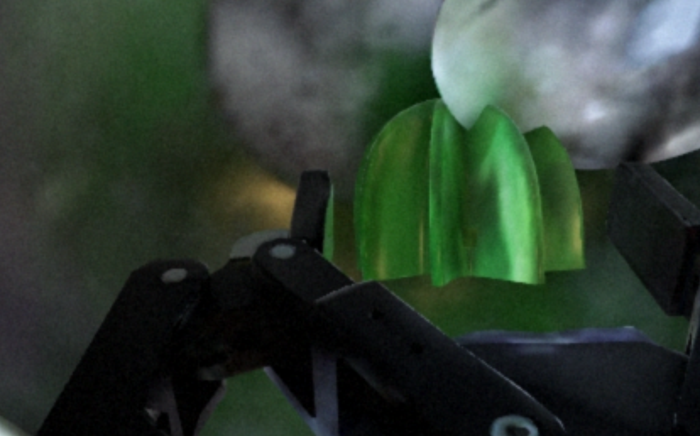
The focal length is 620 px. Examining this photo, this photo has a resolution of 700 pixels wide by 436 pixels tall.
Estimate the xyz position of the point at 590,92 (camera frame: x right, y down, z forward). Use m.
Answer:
(0.056, -0.029, 0.141)

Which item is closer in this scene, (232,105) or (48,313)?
(48,313)

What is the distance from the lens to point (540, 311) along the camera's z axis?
18.4cm

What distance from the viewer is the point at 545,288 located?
0.185 meters

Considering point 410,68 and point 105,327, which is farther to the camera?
point 410,68

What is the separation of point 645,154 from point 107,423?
13.3 cm

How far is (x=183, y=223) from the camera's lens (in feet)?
0.554

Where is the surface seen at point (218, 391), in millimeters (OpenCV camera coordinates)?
(-24, 32, 117)

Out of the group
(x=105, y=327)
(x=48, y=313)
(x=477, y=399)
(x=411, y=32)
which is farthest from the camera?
(x=411, y=32)

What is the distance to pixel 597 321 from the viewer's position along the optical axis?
175 millimetres

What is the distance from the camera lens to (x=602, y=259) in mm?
177

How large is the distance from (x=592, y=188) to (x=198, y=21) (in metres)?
0.117

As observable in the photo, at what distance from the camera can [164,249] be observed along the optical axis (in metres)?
0.165

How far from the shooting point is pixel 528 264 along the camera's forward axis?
0.449ft

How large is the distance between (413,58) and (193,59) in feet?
0.186

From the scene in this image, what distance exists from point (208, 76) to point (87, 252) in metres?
0.052

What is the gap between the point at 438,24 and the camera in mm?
125

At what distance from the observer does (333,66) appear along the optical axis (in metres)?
0.163

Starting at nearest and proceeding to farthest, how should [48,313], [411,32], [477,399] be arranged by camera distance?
[477,399]
[48,313]
[411,32]

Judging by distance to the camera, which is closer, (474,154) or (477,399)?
(477,399)

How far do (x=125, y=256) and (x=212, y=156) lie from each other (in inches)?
1.37

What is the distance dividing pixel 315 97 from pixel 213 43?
30mm

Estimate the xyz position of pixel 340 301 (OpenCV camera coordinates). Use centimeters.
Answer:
(-0.1, 1.2, 9.3)
